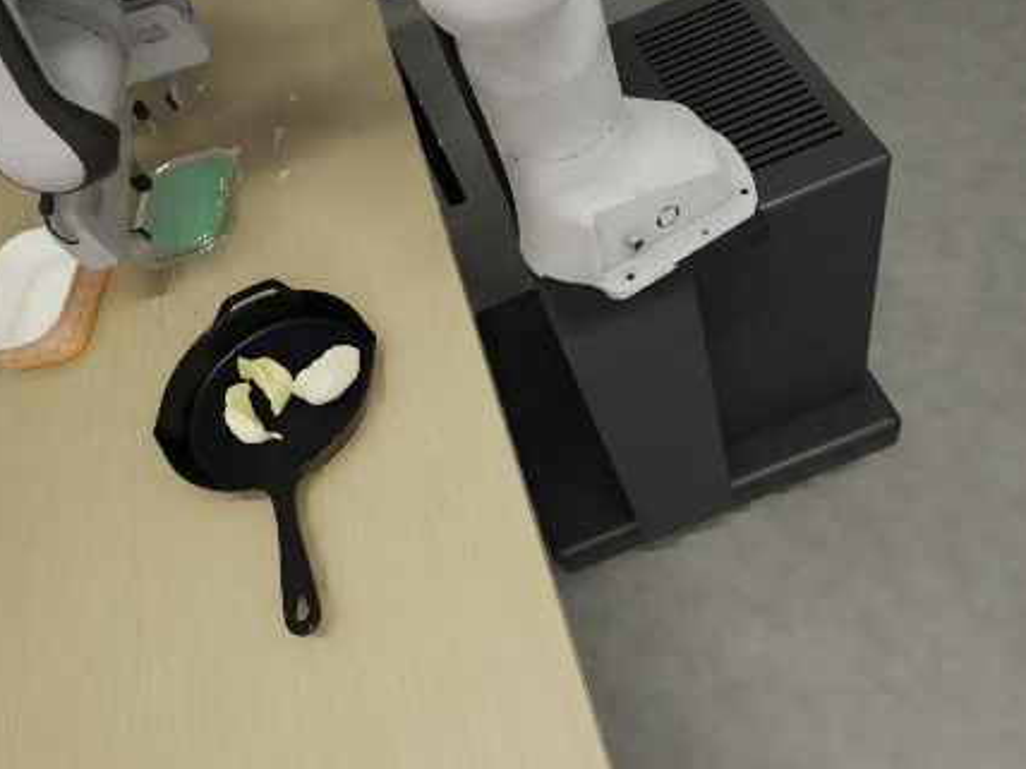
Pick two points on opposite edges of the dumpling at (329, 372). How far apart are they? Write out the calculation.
True size ≈ 6.5 cm
Edge pixels: (304, 398), (355, 347)
Apparent size = √((355 - 304)² + (398 - 347)²) = 72 px
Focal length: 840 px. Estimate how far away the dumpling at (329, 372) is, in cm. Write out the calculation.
Depth = focal length × true size / apparent size = 840 × 6.5 / 72 = 75.8 cm
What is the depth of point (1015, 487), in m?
1.317
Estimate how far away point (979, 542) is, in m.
1.288
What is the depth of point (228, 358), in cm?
83.8
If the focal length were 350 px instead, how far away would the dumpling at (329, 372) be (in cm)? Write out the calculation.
Depth = focal length × true size / apparent size = 350 × 6.5 / 72 = 31.6 cm
